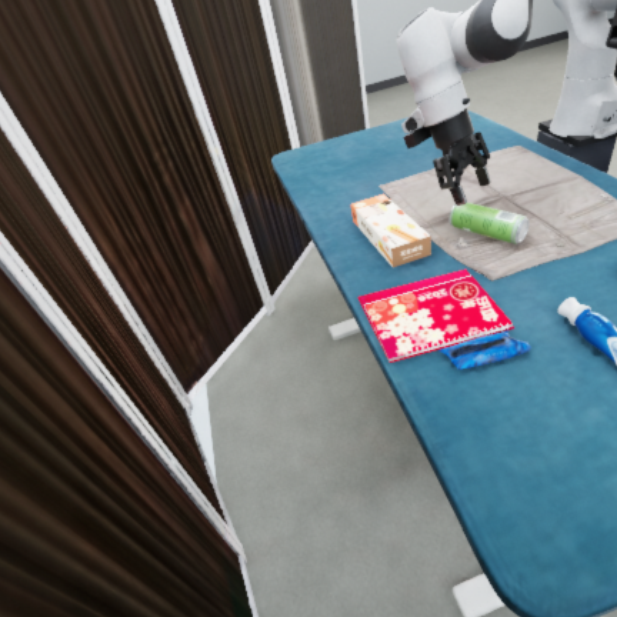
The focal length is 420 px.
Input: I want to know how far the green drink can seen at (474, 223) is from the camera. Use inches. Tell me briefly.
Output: 33.3in or so.
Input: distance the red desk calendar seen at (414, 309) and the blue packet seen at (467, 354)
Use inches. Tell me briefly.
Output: 5.3in or so.
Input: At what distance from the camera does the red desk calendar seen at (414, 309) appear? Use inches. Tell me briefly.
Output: About 29.0in.
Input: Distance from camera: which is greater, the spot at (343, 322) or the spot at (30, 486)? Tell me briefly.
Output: Looks like the spot at (343, 322).
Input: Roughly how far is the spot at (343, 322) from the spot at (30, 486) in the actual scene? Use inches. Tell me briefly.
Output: Around 56.2in, point to point.
